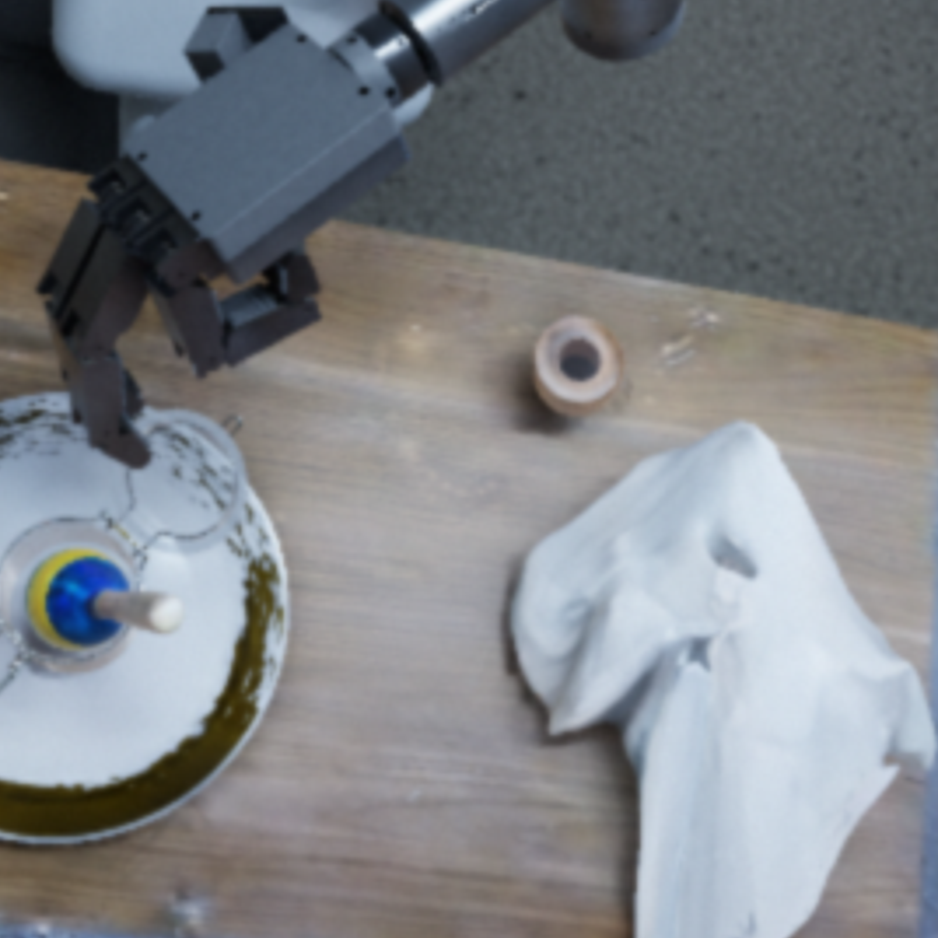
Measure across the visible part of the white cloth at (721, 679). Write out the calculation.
True span ≈ 27.8 cm
Edge pixels: (642, 462), (808, 916)
Span in the image = √((808 - 642)² + (916 - 462)²) = 483 px
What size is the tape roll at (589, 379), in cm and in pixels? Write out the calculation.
True span ≈ 5.9 cm
Edge pixels: (565, 319), (591, 412)
Span in the image = √((591 - 565)² + (412 - 319)²) = 97 px
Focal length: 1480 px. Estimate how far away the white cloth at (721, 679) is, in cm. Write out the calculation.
Distance = focal length × true span / span in the image = 1480 × 27.8 / 483 = 85.2 cm
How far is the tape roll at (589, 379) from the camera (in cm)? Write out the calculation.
Distance = focal length × true span / span in the image = 1480 × 5.9 / 97 = 90.0 cm
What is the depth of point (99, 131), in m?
1.451
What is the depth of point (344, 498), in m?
0.917
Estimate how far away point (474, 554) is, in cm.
91.7
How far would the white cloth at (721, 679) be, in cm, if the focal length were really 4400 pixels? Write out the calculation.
Distance = focal length × true span / span in the image = 4400 × 27.8 / 483 = 253.3 cm
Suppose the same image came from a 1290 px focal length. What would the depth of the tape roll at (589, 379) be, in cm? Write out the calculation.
Distance = focal length × true span / span in the image = 1290 × 5.9 / 97 = 78.5 cm
